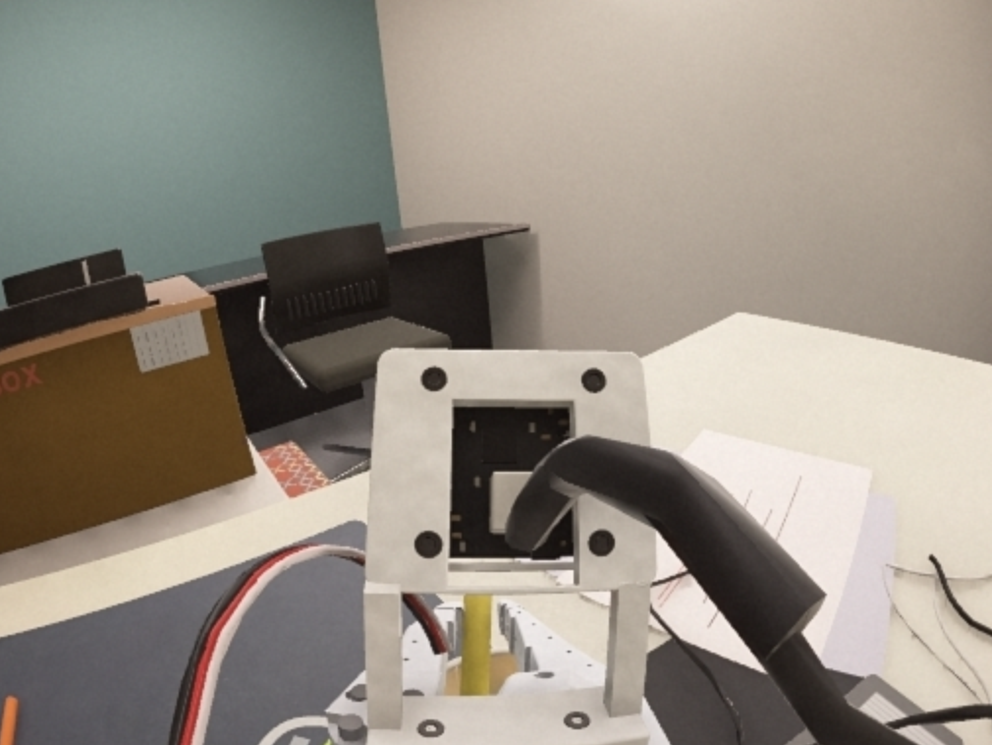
What side-to-side motion aligns the claw with the pale lavender paper sheet at (865, 641) in cm? Right by 26.8 cm
Lateral offset, tool tip to the orange chalk stick at (8, 730) in cm? Left by 28.5 cm
Give the vertical distance between the gripper's pointing direction and the pale lavender paper sheet at (865, 641) in the hand-mounted camera view. Report lengths in cm. Down by 10.4 cm
How far must the jaws travel forward to reach the level of the pale lavender paper sheet at (865, 641) in cm? 5.2 cm
Along the approach direction, how far must the gripper still advance to reach the orange chalk stick at (8, 730) in cm? 2.6 cm
